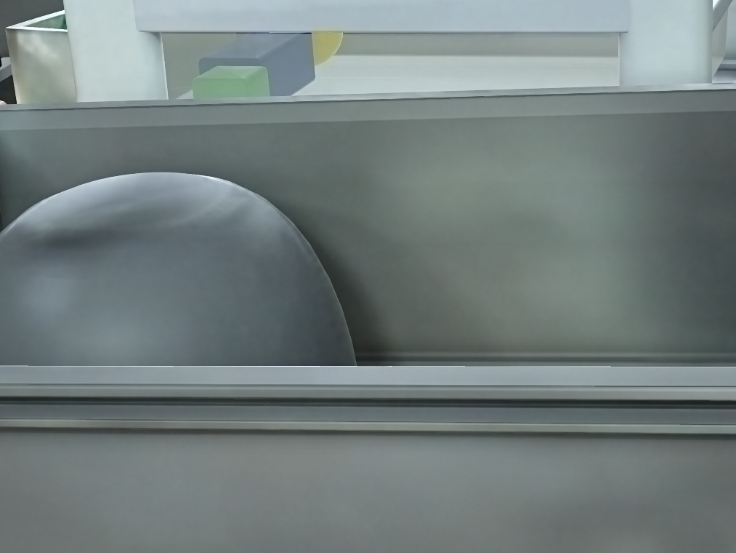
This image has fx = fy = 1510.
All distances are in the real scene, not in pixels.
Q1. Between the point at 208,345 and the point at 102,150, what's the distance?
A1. ~16.2 cm

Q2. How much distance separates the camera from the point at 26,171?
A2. Looks like 65.6 cm.

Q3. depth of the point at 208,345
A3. I'd say 51.6 cm.

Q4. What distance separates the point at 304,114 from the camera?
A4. Approximately 62.6 cm.

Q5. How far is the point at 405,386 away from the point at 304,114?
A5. 29.0 cm

